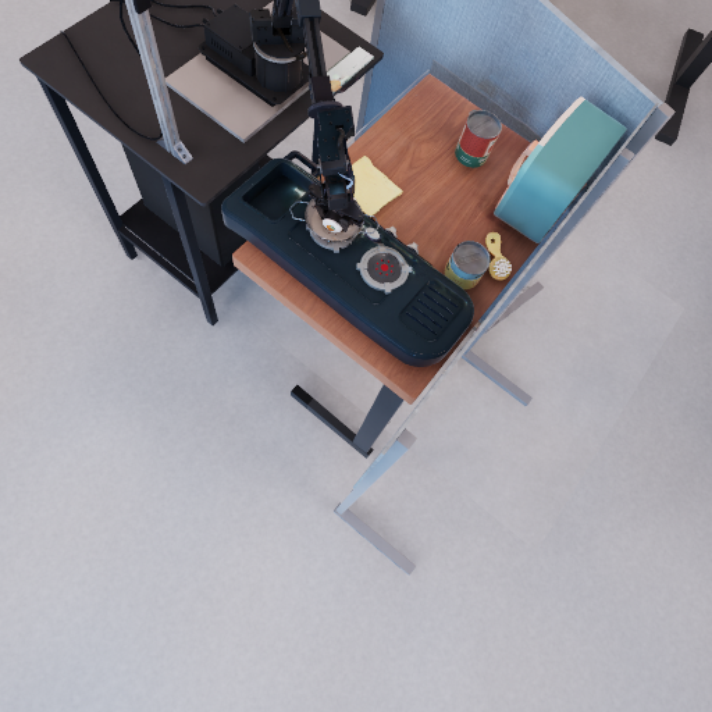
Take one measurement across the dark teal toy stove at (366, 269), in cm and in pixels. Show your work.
Actual size ≈ 45.0 cm
Edges: (249, 178), (457, 341)
Apparent size = sqrt((457 - 249)^2 + (341 - 178)^2) = 264 px
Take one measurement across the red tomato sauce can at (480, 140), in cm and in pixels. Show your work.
Actual size ≈ 6.4 cm
Edges: (461, 132), (493, 145)
Apparent size = sqrt((493 - 461)^2 + (145 - 132)^2) = 35 px
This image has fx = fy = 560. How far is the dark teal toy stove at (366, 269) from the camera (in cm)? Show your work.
Distance = focal length * actual size / apparent size = 560 * 45.0 / 264 = 95.5 cm
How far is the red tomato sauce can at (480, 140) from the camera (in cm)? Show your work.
Distance = focal length * actual size / apparent size = 560 * 6.4 / 35 = 102.4 cm
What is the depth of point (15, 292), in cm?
162.9
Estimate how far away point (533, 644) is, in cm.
145.5
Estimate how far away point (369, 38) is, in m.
2.169
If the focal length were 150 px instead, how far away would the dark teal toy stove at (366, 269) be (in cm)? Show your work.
Distance = focal length * actual size / apparent size = 150 * 45.0 / 264 = 25.6 cm
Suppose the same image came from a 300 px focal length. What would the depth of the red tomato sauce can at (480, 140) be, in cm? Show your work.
Distance = focal length * actual size / apparent size = 300 * 6.4 / 35 = 54.9 cm
